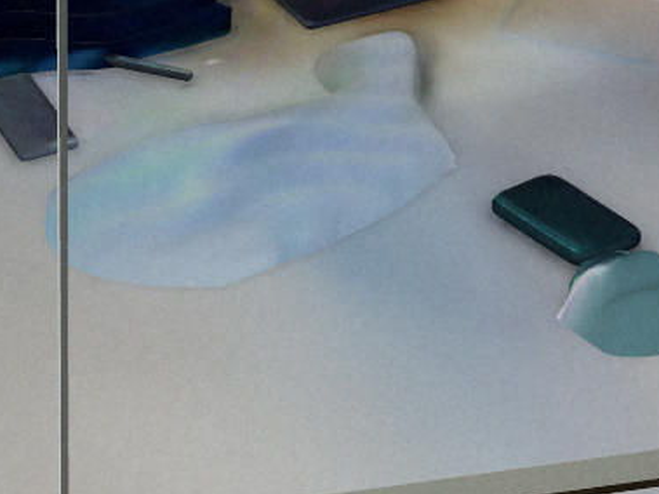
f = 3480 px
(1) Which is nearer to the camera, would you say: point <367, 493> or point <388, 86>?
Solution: point <367, 493>
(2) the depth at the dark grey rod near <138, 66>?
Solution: 12.7 ft
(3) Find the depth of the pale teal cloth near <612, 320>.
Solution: 11.4 ft
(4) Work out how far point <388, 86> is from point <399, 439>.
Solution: 2.1 ft
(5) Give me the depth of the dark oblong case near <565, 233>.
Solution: 11.8 ft
